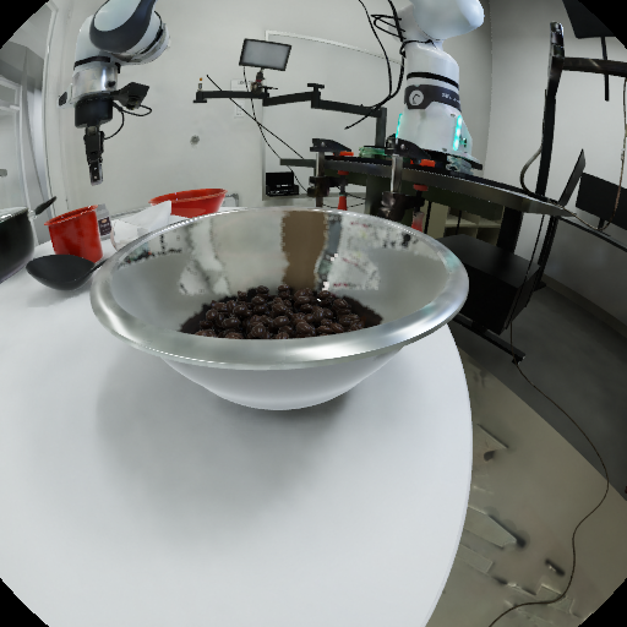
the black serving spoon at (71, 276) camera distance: 271 mm
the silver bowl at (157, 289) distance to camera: 162 mm
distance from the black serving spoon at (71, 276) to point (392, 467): 403 mm
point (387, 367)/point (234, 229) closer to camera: point (387, 367)
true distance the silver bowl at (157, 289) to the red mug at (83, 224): 277 mm
